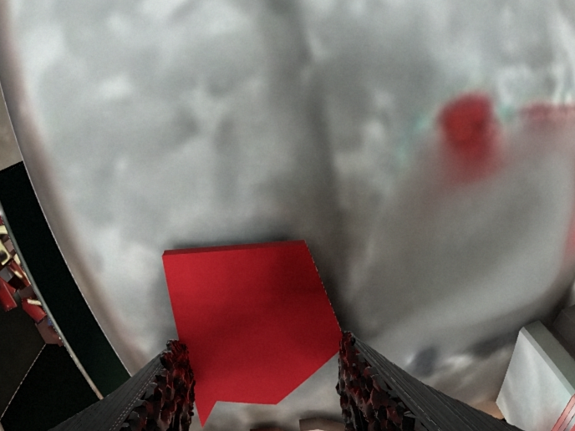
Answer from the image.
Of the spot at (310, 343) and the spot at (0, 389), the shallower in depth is the spot at (310, 343).
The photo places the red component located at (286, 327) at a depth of 87 millimetres.
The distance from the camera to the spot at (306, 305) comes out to 85 millimetres.
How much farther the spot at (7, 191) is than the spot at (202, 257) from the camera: 82 millimetres.
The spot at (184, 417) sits 76 millimetres from the camera.
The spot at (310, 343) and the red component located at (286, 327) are 10 millimetres apart.
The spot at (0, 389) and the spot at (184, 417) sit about 453 millimetres from each other.
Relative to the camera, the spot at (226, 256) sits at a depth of 77 millimetres.
